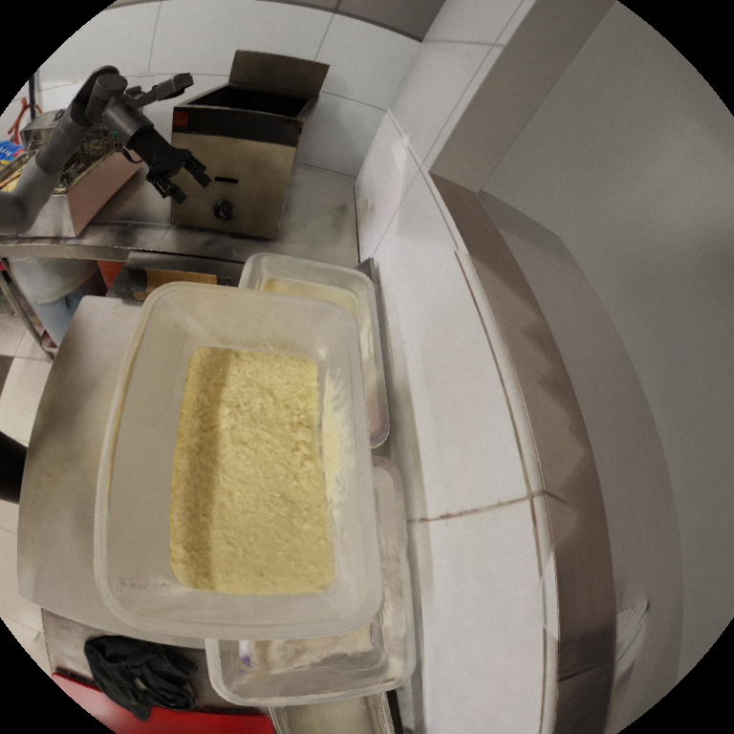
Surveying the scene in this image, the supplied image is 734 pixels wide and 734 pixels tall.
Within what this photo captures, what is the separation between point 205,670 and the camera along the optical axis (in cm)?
24.7

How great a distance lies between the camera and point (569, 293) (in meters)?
0.598

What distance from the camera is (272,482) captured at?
320mm

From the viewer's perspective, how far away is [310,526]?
0.986 ft

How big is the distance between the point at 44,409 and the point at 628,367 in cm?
124.6

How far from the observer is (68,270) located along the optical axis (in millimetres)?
654

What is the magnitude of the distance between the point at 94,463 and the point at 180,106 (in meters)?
0.679

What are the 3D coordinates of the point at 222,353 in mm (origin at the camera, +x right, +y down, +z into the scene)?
(-193, -18, 376)

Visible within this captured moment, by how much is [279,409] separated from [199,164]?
411 mm

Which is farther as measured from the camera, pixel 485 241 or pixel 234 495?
pixel 485 241

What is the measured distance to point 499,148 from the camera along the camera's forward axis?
437 millimetres

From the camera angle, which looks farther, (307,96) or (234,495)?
(307,96)

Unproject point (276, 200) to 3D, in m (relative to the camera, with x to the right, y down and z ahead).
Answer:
(-0.211, -0.389, 0.620)

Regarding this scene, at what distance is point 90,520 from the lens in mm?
281

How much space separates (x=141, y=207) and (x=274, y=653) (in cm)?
105.2

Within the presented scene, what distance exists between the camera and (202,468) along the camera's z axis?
0.298m

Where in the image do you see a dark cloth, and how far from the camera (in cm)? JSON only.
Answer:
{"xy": [169, 651], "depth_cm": 23.8}

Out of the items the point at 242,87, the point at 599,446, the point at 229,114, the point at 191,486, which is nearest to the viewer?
the point at 191,486
